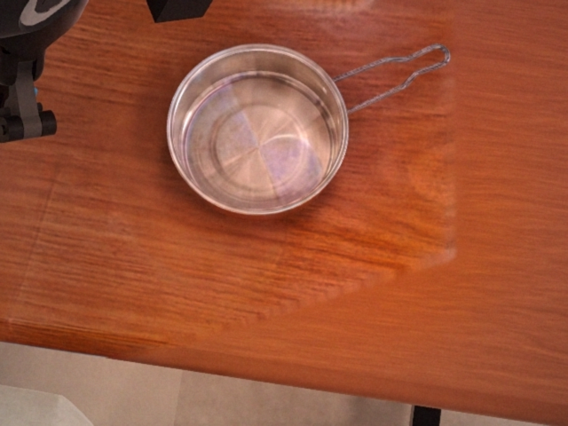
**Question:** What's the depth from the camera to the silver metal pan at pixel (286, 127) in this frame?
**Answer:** Looks like 94.1 centimeters.

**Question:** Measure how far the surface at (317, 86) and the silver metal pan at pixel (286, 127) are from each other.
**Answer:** I'd say 2.9 centimeters.

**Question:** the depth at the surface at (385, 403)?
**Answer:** Estimated at 153.3 centimeters.

